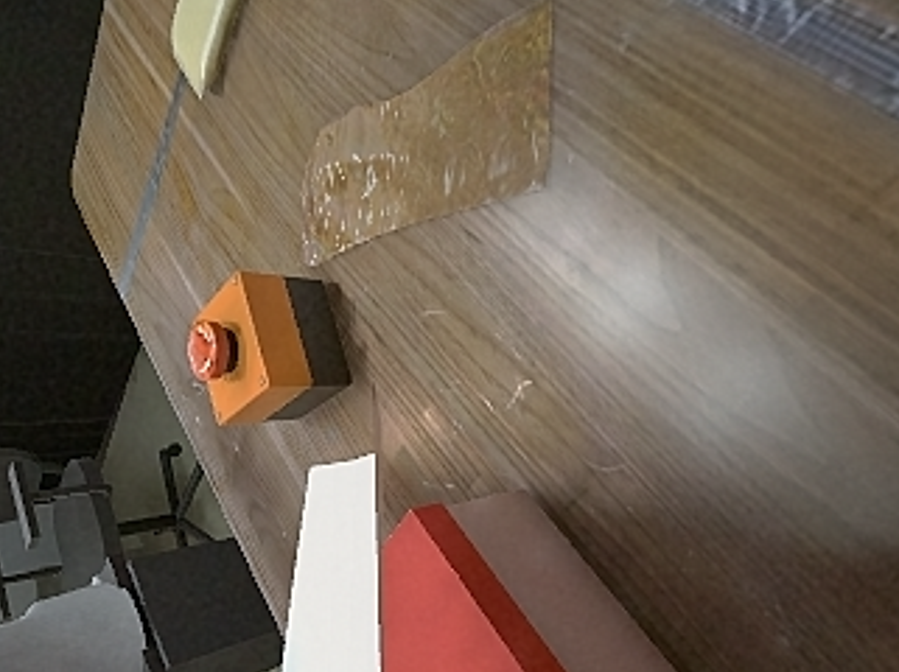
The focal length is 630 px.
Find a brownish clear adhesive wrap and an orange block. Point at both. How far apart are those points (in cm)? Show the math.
Brownish clear adhesive wrap: pixel (502, 99), depth ~ 30.5 cm
Orange block: pixel (267, 340), depth ~ 37.2 cm
Offset across the image ~ 16.7 cm
Depth offset = 37.2 - 30.5 = 6.7 cm
Straight-line distance = sqrt(offset across the image**2 + depth offset**2) = sqrt(16.7**2 + 6.7**2) = 18.0 cm
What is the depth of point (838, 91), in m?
0.210
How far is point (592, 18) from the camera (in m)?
0.271
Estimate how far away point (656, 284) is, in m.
0.259
